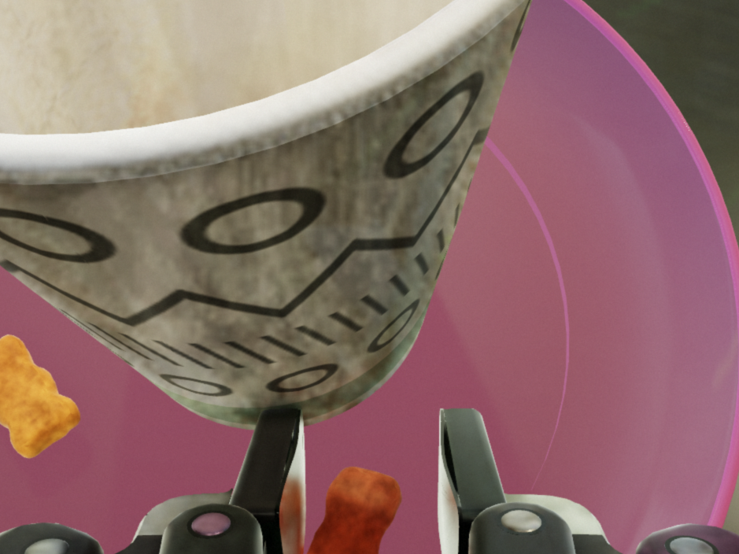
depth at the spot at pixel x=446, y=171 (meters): 0.100
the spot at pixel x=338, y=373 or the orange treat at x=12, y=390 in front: spot at pixel x=338, y=373
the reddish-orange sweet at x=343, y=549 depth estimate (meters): 0.156
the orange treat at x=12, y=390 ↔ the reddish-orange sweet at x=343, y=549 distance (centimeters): 6.6
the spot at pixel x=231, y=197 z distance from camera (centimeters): 7.6
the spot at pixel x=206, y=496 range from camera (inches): 5.1
